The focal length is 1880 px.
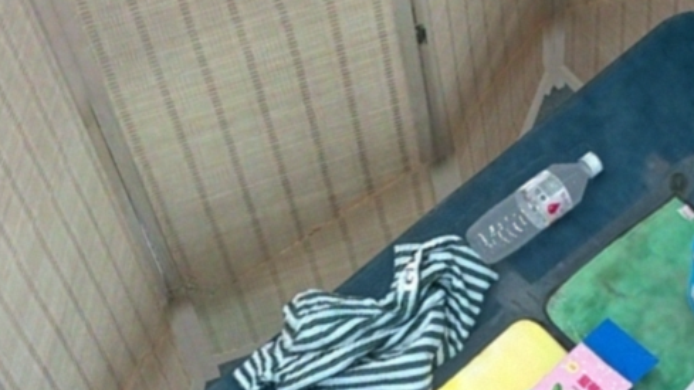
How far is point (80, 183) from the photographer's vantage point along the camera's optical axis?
2751 millimetres

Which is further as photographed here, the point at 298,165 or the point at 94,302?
the point at 298,165

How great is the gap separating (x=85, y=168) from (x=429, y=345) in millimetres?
573

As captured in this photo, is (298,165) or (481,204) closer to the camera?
(481,204)

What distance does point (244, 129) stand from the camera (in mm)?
2921

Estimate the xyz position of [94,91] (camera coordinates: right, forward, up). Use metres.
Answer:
(-0.370, 2.740, 0.152)

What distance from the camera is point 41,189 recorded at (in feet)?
8.509

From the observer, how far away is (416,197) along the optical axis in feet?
10.591

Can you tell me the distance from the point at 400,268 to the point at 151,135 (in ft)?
1.458

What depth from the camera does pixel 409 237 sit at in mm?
2797

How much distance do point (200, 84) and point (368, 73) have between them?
26.8 cm

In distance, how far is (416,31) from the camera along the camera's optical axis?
2812 millimetres

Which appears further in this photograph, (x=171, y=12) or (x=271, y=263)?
(x=271, y=263)

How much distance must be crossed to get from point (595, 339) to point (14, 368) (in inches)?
31.46

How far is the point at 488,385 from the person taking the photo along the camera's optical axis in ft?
8.704

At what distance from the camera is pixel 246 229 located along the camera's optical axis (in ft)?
10.360

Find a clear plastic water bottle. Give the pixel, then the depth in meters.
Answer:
[486,236], 2.704 meters

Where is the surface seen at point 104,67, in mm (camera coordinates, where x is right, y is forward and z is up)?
(-350, 2700, 184)
